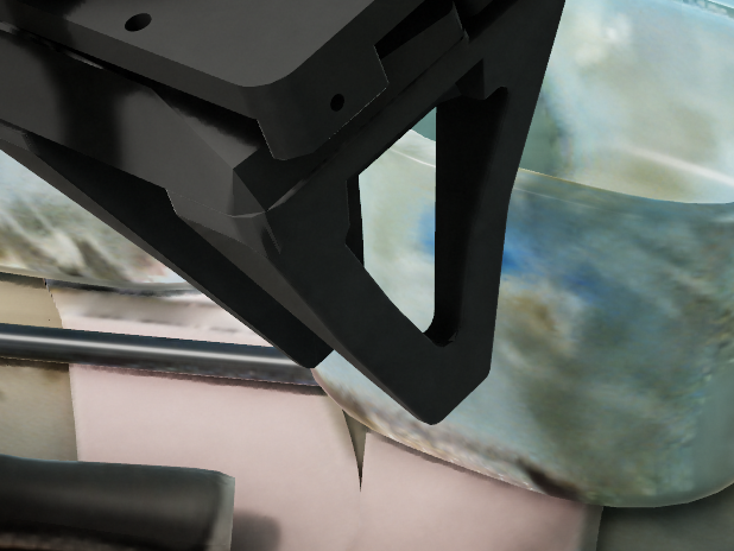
the depth at the thin black rod @ <201, 354>?
a: 1272 millimeters b: 2293 millimeters c: 706 millimeters
-> c
the depth at point <620, 467>?
a: 1120 millimeters b: 1884 millimeters c: 666 millimeters
-> c
the depth at point <573, 548>?
a: 269 millimeters b: 423 millimeters c: 665 millimeters
-> c
the depth at point <672, 229>?
a: 1362 millimeters b: 635 millimeters
-> b
the depth at point <244, 247>?
a: 828 millimeters b: 485 millimeters
-> b
the depth at point <144, 545>?
a: 2313 millimeters b: 1228 millimeters c: 652 millimeters d: 346 millimeters
-> c
